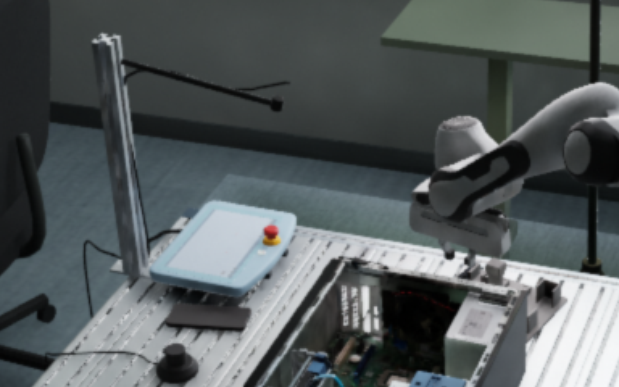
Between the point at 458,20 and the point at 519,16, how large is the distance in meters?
0.168

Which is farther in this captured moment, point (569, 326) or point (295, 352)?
point (569, 326)

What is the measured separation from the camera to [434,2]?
4.331 m

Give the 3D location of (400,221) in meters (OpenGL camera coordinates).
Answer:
(0.287, -0.089, -4.829)

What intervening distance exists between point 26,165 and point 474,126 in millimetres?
1463

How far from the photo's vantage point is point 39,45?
3.818 m

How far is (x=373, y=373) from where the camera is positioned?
2706mm

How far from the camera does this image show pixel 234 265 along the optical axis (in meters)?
2.981

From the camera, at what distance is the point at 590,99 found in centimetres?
239.9

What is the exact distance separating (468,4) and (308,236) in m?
1.391

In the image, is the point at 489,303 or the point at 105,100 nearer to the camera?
the point at 489,303

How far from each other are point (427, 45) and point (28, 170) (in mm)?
1113

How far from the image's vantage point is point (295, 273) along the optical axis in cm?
302.9

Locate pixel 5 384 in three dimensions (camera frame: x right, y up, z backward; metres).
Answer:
(-0.835, -0.525, -4.201)

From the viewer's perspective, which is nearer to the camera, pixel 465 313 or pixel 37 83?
pixel 465 313

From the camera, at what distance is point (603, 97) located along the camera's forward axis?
2.399 m

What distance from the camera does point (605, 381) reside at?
8.794 ft

